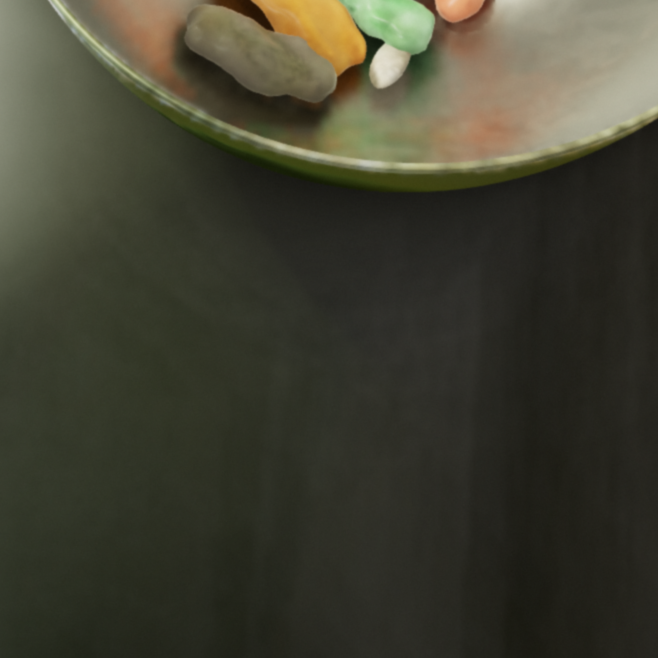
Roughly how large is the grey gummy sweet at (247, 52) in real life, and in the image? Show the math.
Real size ~ 2.7 cm
Edge pixels: (187, 28), (334, 87)
Size in pixels = sqrt((334 - 187)**2 + (87 - 28)**2) = 158 px
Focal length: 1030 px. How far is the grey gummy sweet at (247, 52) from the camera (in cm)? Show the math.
Depth = focal length * real size / size in pixels = 1030 * 2.7 / 158 = 17.6 cm
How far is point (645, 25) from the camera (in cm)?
16.6
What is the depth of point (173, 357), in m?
0.179
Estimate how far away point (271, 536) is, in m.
0.171
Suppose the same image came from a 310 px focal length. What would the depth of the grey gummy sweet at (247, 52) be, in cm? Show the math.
Depth = focal length * real size / size in pixels = 310 * 2.7 / 158 = 5.3 cm
